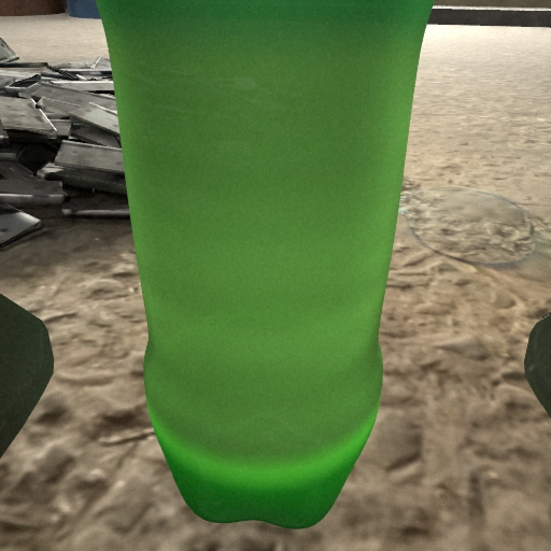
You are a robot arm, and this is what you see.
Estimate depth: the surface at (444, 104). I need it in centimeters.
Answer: 77.2 cm
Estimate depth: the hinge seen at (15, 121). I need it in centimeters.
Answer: 39.9 cm
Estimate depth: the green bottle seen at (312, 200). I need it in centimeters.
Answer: 10.7 cm
